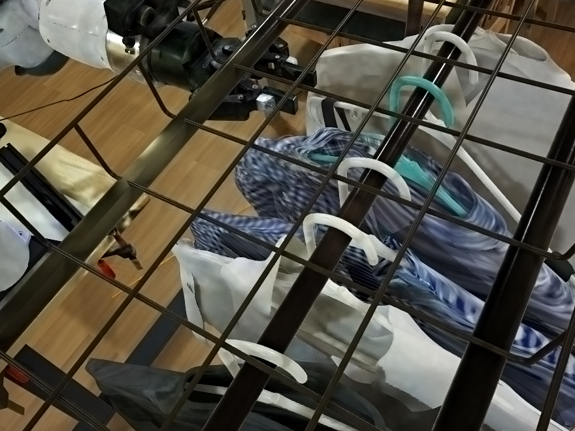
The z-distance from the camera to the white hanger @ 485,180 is 20 inches.
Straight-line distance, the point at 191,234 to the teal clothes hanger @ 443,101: 71 inches.
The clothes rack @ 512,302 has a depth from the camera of 9 inches.
